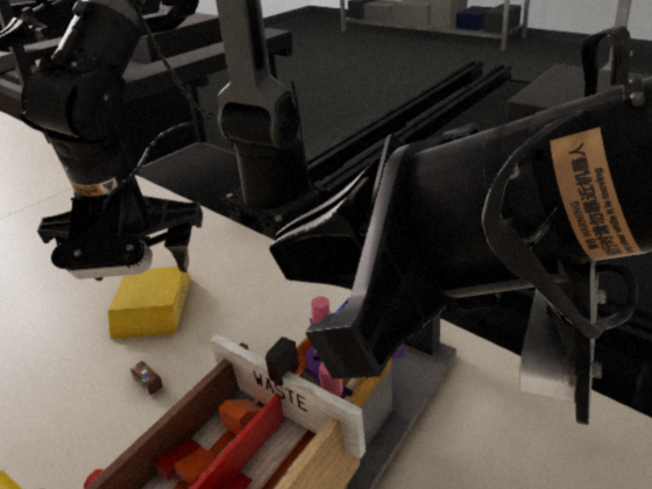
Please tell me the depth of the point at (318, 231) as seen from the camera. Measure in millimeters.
249
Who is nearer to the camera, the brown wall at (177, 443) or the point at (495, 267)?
point at (495, 267)
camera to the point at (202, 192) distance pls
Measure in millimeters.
1973
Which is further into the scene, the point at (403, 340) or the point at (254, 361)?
point at (254, 361)
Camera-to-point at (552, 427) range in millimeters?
511
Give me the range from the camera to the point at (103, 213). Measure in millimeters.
519
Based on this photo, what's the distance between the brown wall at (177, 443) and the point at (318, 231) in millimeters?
239
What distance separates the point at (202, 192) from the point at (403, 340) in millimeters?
1853
